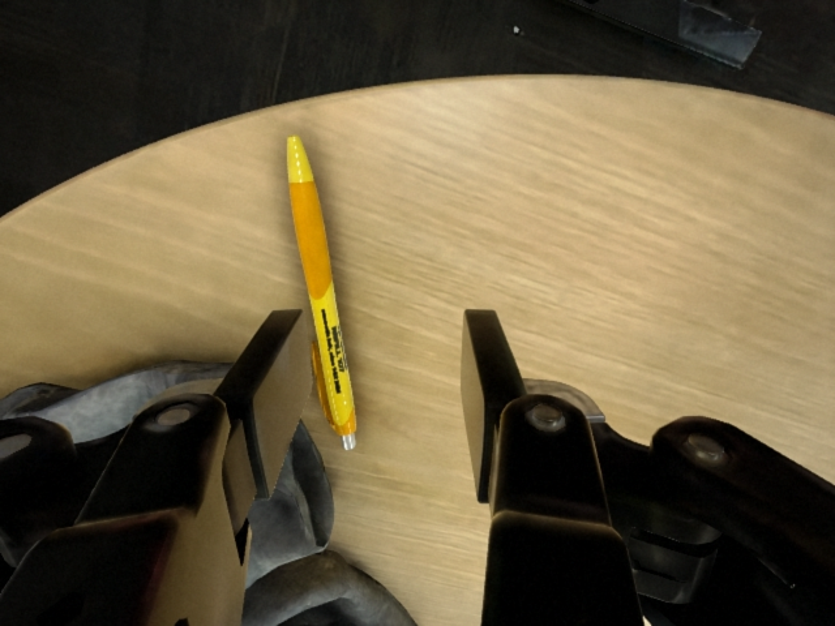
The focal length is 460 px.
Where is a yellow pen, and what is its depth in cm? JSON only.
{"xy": [304, 194], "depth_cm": 16.8}
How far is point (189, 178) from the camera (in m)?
0.175
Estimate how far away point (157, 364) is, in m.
0.199
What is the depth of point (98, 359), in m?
0.205
